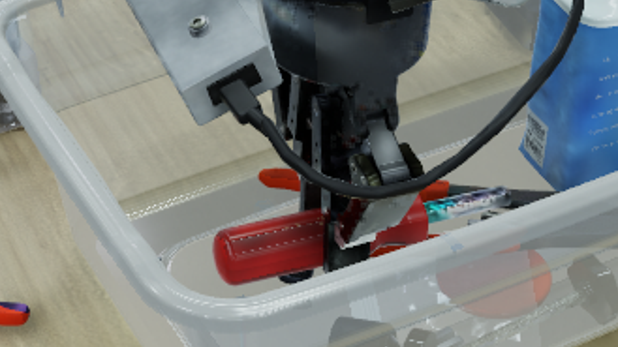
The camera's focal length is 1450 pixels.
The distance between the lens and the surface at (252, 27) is 55.0 cm.
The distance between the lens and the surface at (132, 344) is 73.2 cm.
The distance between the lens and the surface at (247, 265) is 70.1 cm.
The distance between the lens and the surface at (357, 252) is 71.3 cm.
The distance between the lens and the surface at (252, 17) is 55.7 cm.
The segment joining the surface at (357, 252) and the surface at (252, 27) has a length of 19.4 cm.
